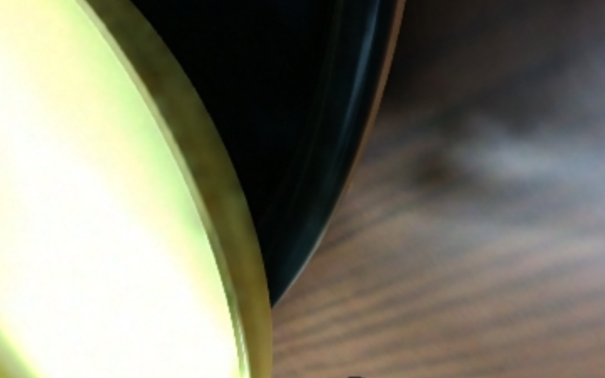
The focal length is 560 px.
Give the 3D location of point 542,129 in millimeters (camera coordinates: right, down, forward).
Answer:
(41, -10, 104)

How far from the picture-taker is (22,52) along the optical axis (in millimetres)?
134

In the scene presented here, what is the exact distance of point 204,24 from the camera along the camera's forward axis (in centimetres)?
11.8

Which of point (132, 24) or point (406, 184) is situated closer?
point (132, 24)

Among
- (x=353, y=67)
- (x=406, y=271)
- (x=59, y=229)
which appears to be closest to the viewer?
(x=353, y=67)

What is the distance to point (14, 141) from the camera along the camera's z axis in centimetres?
15.2

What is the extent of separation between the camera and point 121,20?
0.094 metres

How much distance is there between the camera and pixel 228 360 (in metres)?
0.134

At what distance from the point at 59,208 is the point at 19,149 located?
21mm

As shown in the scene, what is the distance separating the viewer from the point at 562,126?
0.103 meters

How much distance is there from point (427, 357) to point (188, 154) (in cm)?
8.8

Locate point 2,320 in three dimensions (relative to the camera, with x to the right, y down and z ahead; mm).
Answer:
(-115, 50, 203)

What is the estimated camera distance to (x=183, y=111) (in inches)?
3.75

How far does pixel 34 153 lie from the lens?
0.485ft

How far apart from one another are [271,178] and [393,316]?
47 mm

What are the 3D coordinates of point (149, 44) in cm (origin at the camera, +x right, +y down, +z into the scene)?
(-2.7, -2.6, 9.7)

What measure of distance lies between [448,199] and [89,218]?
0.296 ft

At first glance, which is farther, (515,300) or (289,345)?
(289,345)

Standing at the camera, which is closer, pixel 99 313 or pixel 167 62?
pixel 167 62

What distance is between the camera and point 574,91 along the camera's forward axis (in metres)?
0.099

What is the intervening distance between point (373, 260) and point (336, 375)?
0.155 feet

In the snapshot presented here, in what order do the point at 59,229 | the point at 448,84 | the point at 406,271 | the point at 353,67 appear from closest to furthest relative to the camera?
the point at 353,67
the point at 448,84
the point at 406,271
the point at 59,229

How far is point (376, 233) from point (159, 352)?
0.067 m
